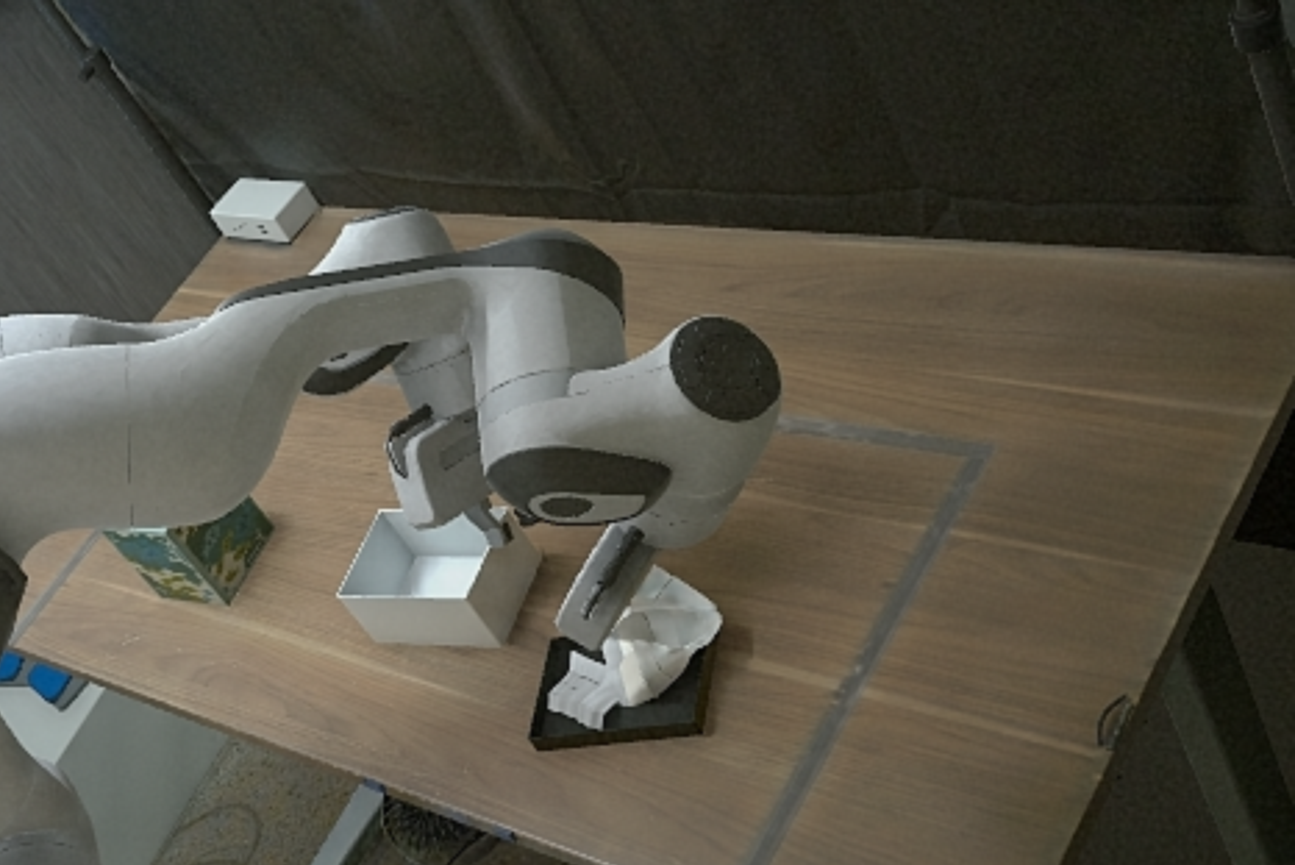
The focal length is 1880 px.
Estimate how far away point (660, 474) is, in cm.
112.0
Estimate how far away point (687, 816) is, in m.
1.56
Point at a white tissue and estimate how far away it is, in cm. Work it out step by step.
Pixel: (679, 627)
Edges: (576, 717), (695, 589)
Size in the image = √((695 − 576)² + (717 − 589)²) = 175 px
True size ≈ 15.5 cm
Distance = focal length × true size / size in the image = 1880 × 15.5 / 175 = 166.5 cm
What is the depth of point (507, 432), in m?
1.12
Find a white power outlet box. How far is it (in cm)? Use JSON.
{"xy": [273, 215], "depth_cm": 247.8}
